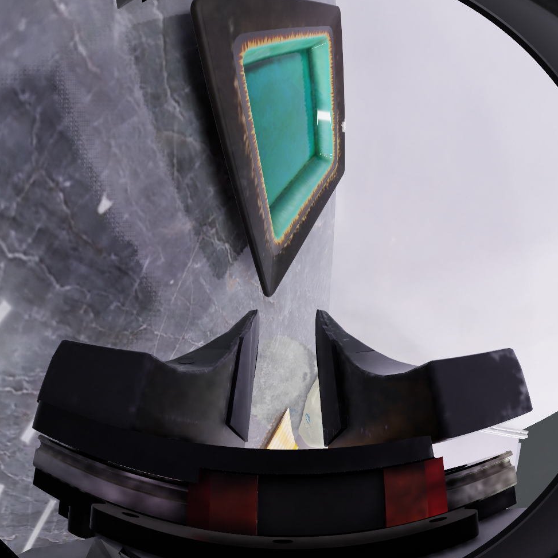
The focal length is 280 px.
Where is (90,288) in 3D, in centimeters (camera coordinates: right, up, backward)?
(-8.4, -0.5, -10.4)

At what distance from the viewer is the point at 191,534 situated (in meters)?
0.02

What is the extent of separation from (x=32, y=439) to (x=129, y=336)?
0.263 feet

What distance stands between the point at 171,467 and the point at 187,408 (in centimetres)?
2.4

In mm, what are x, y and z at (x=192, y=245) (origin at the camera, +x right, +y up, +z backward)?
(-53, 20, -161)

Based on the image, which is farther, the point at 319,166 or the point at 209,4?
the point at 319,166

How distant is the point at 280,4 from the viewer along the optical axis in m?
0.10

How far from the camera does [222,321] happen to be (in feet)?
0.72

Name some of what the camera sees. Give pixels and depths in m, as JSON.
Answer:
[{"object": "square plate", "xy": [275, 156], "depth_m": 0.203}]

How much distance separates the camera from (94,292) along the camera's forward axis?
0.11 meters

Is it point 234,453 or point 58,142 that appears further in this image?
point 58,142

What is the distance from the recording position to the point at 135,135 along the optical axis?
3.93 inches

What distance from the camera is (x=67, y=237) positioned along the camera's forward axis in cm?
8.7

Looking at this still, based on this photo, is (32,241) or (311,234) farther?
(311,234)

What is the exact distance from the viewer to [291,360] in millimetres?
453

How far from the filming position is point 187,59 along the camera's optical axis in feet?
0.34

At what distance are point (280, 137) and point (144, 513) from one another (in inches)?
8.96

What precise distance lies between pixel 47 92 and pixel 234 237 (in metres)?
0.16
